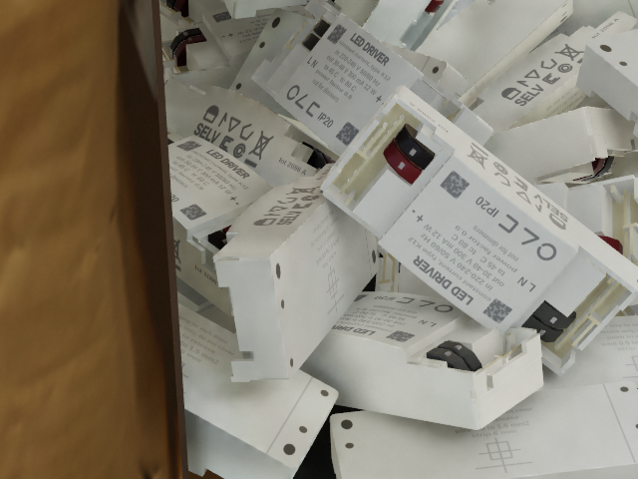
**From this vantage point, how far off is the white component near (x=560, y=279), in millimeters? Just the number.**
536

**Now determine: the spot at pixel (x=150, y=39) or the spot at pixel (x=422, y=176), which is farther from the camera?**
spot at pixel (x=422, y=176)

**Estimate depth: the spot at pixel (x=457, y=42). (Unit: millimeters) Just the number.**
648

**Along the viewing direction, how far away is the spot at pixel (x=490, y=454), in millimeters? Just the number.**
523

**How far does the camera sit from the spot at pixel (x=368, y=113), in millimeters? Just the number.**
581

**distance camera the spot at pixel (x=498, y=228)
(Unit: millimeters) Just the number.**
528

